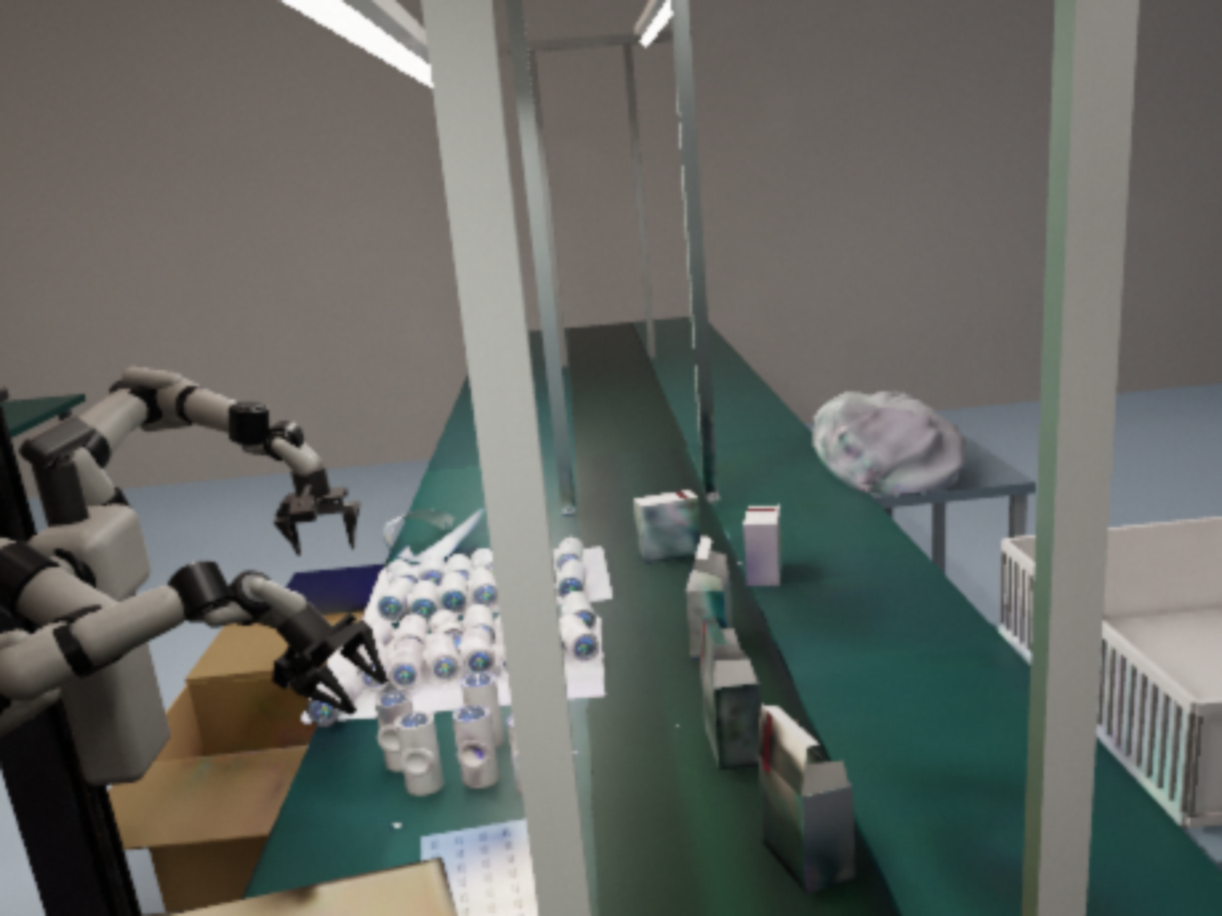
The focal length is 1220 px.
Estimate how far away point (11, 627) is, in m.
1.841
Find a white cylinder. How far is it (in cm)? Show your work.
Pixel: (413, 760)
Endpoints: (412, 711), (426, 796)
Size in pixels = sqrt((426 - 412)**2 + (796 - 711)**2) = 86 px
Real size ~ 11.1 cm
Distance from the camera = focal length * real size / size in pixels = 1220 * 11.1 / 86 = 157.5 cm
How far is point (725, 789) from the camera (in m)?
1.498
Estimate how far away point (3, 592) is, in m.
1.675
